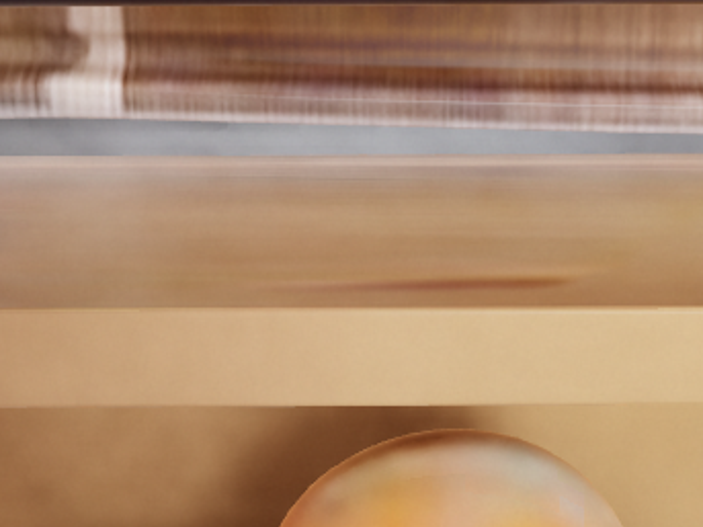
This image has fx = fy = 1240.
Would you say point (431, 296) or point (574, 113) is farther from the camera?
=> point (574, 113)
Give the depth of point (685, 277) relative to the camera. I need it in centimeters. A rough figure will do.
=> approximately 15 cm
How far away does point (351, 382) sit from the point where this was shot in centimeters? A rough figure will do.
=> approximately 14 cm
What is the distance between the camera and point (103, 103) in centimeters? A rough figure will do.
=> approximately 24 cm
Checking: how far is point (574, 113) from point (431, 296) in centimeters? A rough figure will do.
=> approximately 10 cm
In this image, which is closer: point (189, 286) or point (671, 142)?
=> point (189, 286)
